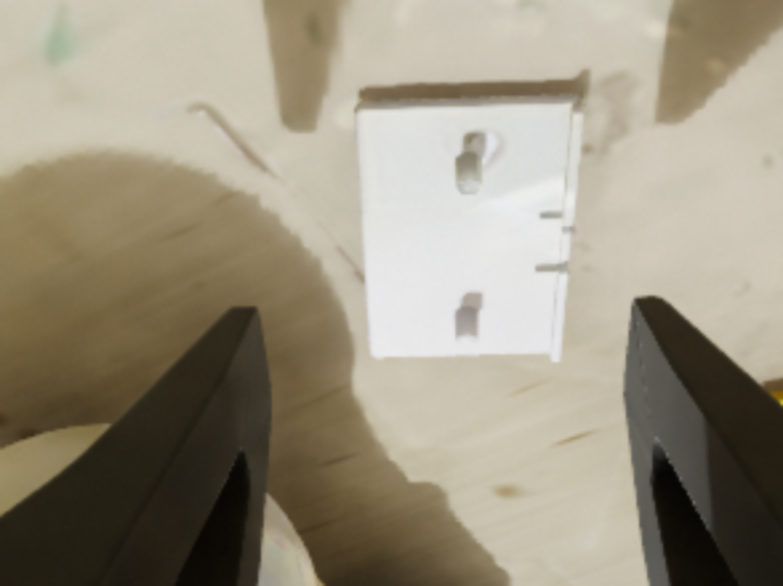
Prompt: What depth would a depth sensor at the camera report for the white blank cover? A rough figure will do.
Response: 13 centimeters

